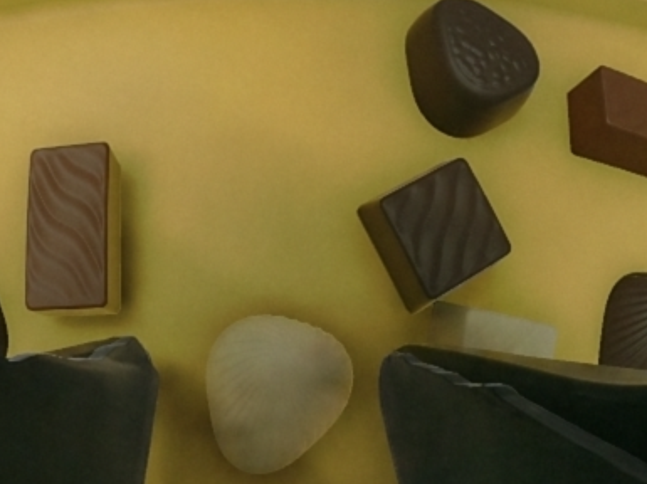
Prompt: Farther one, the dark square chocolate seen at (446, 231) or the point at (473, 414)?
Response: The dark square chocolate seen at (446, 231).

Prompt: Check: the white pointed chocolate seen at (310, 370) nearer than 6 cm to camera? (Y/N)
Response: N.

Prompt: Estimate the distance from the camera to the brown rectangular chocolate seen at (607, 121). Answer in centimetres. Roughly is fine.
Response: 12 cm.

